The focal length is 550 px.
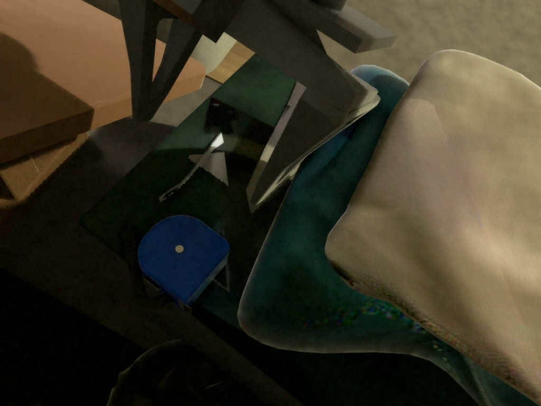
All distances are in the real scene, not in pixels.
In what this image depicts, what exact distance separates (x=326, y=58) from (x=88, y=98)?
0.213 meters

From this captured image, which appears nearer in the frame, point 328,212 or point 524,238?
point 524,238

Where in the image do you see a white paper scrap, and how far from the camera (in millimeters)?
(218,165), 482 millimeters

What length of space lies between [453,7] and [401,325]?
69.7 centimetres

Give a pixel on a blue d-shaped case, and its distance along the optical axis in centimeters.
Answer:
[164, 265], 40.8 centimeters

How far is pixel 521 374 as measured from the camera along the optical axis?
0.208 m

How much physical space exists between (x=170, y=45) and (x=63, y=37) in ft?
0.637

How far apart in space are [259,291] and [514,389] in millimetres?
154

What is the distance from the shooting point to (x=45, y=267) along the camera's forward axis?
592mm

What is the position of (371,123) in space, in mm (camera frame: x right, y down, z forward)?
(52, -41, 283)

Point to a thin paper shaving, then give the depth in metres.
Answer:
(212, 147), 0.487 metres

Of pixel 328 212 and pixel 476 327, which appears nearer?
pixel 476 327

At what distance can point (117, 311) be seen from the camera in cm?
58.1

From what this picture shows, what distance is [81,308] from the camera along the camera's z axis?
578 mm

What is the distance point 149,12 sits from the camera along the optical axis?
9.61 inches

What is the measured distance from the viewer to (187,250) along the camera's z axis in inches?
16.35

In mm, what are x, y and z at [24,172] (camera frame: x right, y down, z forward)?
(-259, -32, 573)

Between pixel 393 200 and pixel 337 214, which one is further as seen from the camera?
pixel 337 214

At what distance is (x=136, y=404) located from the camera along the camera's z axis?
45.3 centimetres

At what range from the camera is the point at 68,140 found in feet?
2.065
